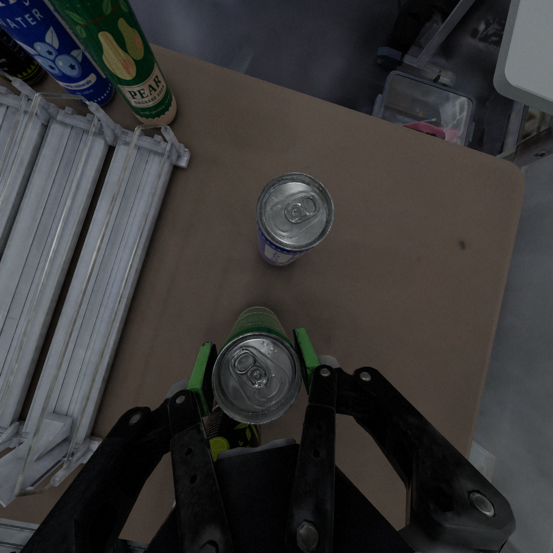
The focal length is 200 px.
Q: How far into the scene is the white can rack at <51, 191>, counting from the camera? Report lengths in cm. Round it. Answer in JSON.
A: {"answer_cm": 24}
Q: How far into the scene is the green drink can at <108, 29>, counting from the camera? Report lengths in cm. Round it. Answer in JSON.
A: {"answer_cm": 16}
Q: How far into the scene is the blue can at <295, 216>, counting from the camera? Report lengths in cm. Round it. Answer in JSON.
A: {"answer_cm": 13}
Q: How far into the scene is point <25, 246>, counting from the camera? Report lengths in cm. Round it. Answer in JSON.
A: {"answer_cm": 23}
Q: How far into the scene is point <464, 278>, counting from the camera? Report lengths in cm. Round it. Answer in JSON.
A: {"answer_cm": 28}
